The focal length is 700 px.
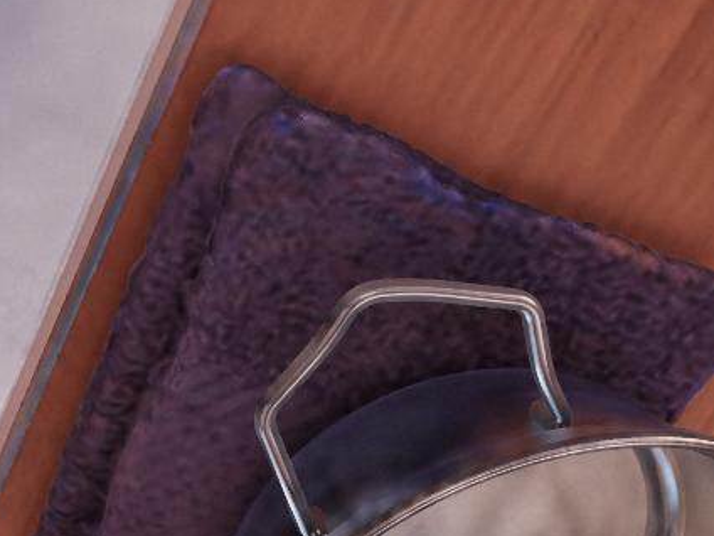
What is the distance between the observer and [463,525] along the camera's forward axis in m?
0.129

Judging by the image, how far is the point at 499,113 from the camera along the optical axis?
127 millimetres

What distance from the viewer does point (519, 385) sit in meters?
0.108

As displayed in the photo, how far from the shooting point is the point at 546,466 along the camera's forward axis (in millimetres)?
130

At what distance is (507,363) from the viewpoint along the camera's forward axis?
0.429 ft

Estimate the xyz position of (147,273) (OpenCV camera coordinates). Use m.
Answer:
(-0.035, 0.001, 0.110)

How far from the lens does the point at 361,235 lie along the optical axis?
11.3 cm

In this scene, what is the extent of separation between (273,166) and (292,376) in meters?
0.038

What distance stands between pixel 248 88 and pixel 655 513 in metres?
0.108

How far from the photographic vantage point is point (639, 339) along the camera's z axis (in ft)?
0.446

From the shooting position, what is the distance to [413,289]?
78 mm

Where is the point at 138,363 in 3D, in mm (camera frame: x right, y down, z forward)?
(-38, 16, 114)

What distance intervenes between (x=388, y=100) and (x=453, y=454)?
0.194 ft

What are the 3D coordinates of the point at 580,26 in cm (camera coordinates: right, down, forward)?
(3.5, -4.0, 12.6)

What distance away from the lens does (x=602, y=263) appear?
12.8 cm
